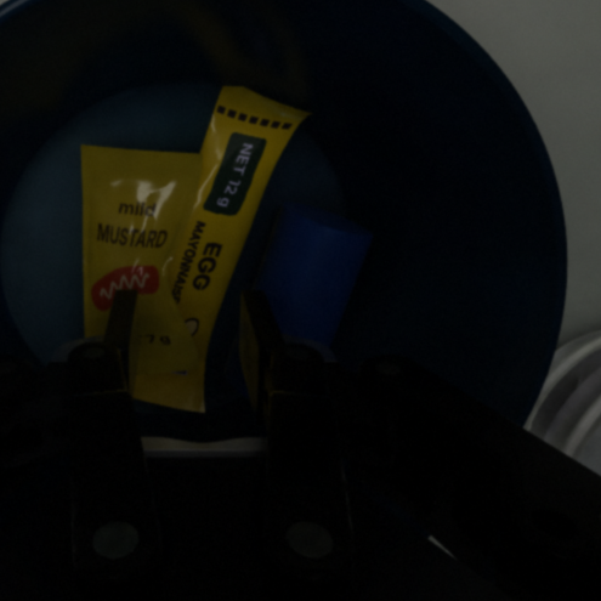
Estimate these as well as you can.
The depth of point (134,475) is 9.0 cm.
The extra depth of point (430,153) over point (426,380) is 3.3 cm.
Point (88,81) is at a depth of 14.4 cm.
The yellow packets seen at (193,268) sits 18.8 cm from the camera.
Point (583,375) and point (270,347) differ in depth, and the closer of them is point (270,347).
